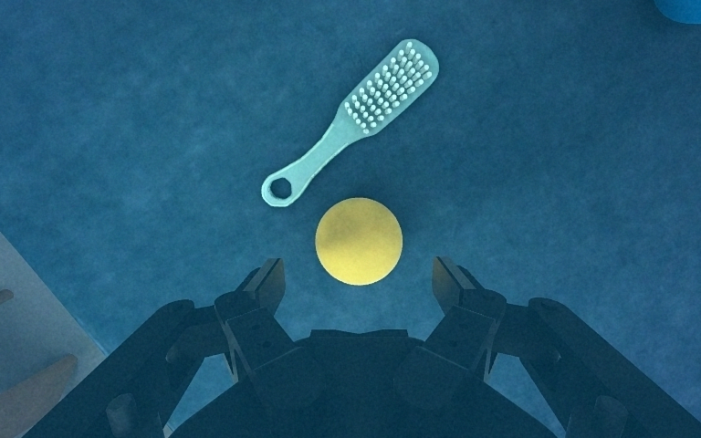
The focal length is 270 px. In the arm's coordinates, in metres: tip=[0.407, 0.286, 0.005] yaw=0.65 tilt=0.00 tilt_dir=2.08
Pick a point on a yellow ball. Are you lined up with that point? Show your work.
Yellow ball: at (375, 240)
Spot straight below the gripper: (357, 257)
Error right in the picture ≈ 0.011 m
Error up in the picture ≈ 0.009 m
Picture right, in the arm's axes = (cos(yaw), sin(yaw)) = (cos(0.65), sin(0.65)) = (0.796, 0.605)
Picture up, in the arm's axes = (-sin(yaw), cos(yaw)) = (-0.605, 0.796)
Move = error right * picture right + error up * picture up = 0.011 * (0.796, 0.605) + 0.009 * (-0.605, 0.796) = (0.003, 0.014) m
New position = tip + move = (0.407, 0.286) + (0.003, 0.014) = (0.410, 0.300) m
Distance to move = sqrt(0.003^2 + 0.014^2) = 0.014 m
Lined up (within 0.02 m)? 0.014 < 0.02, so yes
